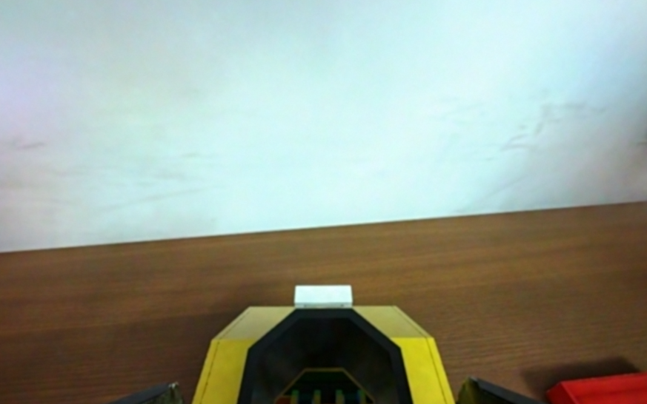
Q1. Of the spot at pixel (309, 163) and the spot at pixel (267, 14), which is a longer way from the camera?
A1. spot at pixel (309, 163)

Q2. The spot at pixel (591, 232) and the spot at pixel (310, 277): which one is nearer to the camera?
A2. spot at pixel (310, 277)

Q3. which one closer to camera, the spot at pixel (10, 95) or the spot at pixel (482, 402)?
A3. spot at pixel (482, 402)

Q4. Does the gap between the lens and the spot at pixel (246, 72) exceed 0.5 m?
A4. no

